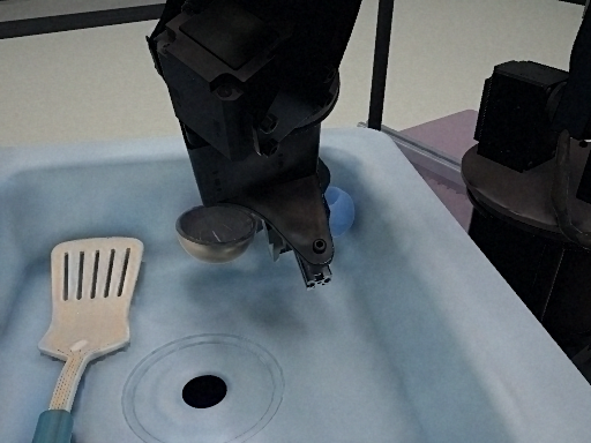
Do you think the slotted spatula located at (103, 331) or point (484, 132) is closer to the camera?

the slotted spatula located at (103, 331)

Point (59, 441) closer than 90 millimetres to the lens? Yes or no?

no

How far away from the viewer does point (64, 407) sit? Write numbers in words.

two hundred nineteen millimetres

Point (38, 212) and point (249, 254): distance? Write numbers in words.

one hundred eleven millimetres

From the camera, how far is point (249, 254)? Write numbers in words.

three hundred twenty-six millimetres

Which of these two is further from the camera: point (566, 218), point (38, 212)?

point (38, 212)

If you stretched a string from point (566, 218) straight to the slotted spatula located at (103, 331), how long would it be? Write numbers in words.

two hundred eleven millimetres

Please tell me the depth of point (139, 393) as seen from the camera. Write numbers in words.

two hundred forty-four millimetres

